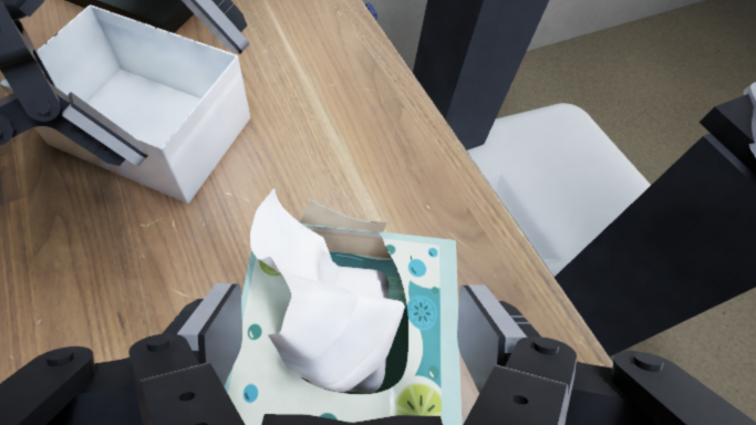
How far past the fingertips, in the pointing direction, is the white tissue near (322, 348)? Around 0.044 metres to go.
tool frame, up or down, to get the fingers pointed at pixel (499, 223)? The gripper should go down.
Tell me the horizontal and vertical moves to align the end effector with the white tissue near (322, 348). Just 0.011 metres left and 0.036 metres down.
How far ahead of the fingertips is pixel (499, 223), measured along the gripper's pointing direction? Close to 0.267 metres.
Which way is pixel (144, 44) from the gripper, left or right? left
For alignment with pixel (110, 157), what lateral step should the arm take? Looks like 0.105 metres left.
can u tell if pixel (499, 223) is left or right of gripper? I'd say right.
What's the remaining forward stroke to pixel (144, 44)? 0.324 metres or so.
